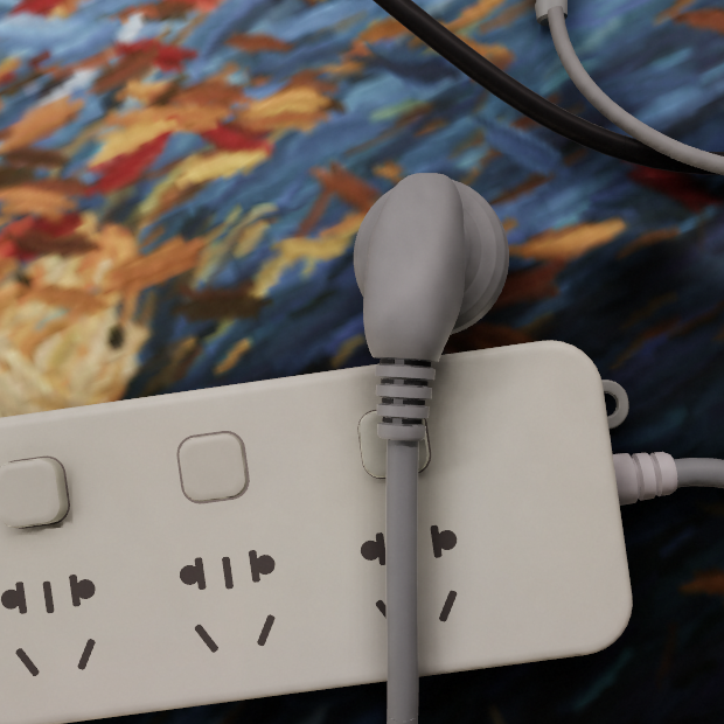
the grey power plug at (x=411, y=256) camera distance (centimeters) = 15.5
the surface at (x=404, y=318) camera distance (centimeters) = 15.2
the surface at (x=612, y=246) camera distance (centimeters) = 19.1
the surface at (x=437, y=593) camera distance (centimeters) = 16.6
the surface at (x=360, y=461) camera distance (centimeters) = 17.1
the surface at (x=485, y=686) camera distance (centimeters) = 19.0
